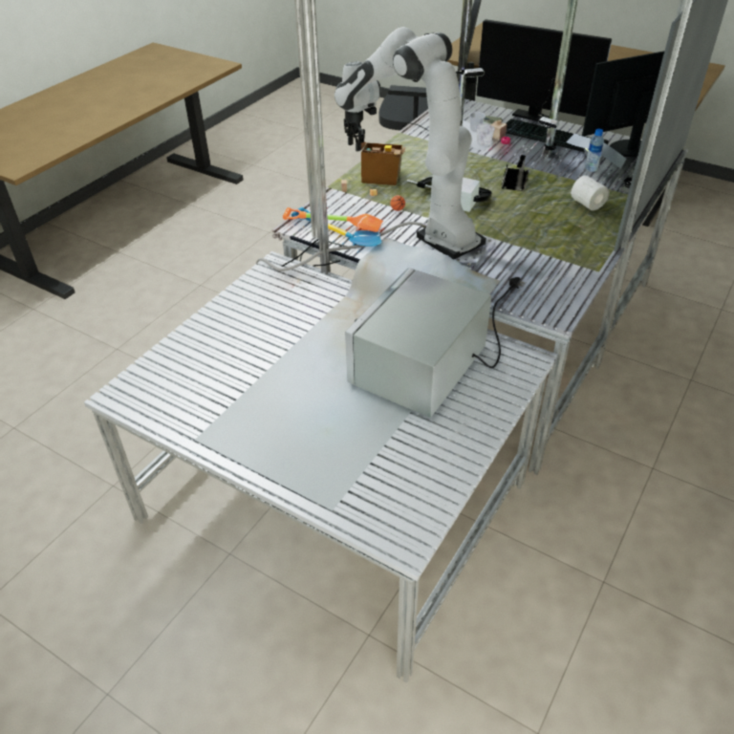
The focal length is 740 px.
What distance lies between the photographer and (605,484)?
114.36 inches

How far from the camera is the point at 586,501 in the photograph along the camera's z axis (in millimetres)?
2845

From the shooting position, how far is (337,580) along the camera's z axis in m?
2.61

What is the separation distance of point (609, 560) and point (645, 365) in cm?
111.3

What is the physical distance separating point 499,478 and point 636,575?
0.61 meters

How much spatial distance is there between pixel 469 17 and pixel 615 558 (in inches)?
87.20

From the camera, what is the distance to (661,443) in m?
3.05

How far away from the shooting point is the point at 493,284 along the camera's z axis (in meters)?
2.63

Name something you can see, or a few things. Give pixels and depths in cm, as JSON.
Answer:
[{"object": "blue toy shovel", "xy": [370, 239], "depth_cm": 282.5}, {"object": "silver metal holder", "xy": [517, 179], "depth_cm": 317.9}, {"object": "black keyboard", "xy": [531, 128], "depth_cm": 350.5}, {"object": "microwave oven", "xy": [419, 325], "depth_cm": 226.5}, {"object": "cardboard box", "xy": [376, 171], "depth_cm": 313.5}, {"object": "white toilet paper roll", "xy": [585, 184], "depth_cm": 295.2}]

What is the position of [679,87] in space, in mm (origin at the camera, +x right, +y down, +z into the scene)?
(1138, -1019, 2680)

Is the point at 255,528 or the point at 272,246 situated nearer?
the point at 255,528

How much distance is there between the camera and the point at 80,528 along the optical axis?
278.1 centimetres

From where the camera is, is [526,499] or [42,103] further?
[42,103]

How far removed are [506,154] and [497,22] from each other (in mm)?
630

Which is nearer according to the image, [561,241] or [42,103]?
[561,241]

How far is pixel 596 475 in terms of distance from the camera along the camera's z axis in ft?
9.63

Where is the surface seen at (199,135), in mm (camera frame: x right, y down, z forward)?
(-1056, -1458, 4626)

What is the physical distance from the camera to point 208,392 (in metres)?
2.39
